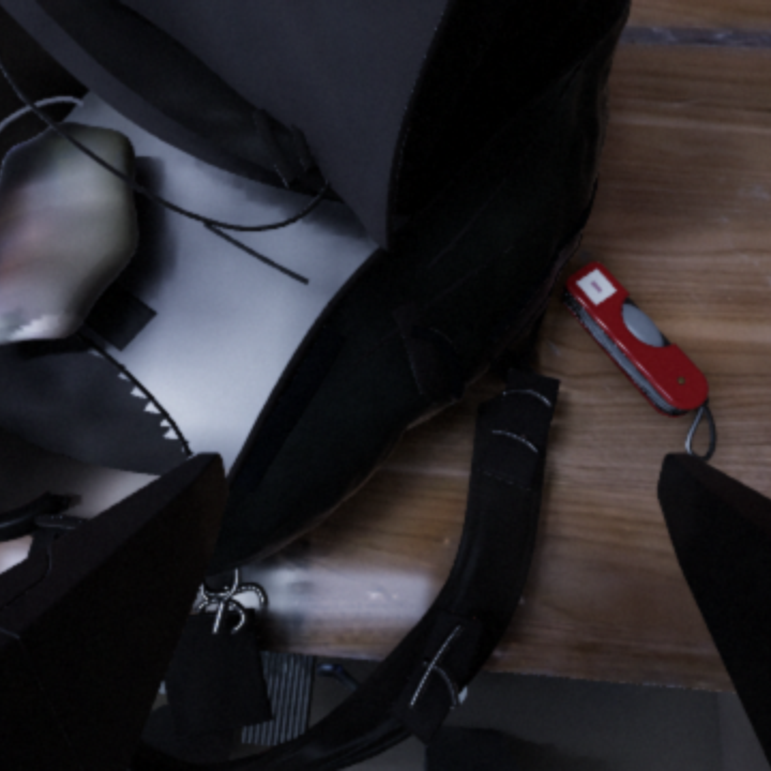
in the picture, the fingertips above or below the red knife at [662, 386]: below
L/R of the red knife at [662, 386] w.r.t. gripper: right
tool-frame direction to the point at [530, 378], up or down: down
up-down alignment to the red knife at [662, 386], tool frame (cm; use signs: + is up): -9.4
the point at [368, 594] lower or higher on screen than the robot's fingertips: lower
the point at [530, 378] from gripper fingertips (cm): 22.6
